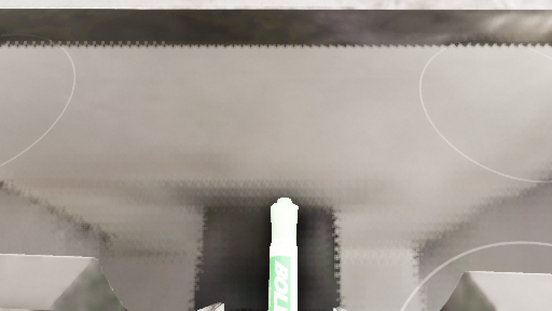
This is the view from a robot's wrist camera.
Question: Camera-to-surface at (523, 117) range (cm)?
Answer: ~25.8 cm.

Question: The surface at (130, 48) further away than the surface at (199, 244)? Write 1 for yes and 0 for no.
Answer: 1

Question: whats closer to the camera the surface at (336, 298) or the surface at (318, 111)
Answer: The surface at (336, 298).

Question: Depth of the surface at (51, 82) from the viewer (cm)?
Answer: ~28.5 cm.

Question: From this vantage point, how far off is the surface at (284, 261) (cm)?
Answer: ~18.9 cm.

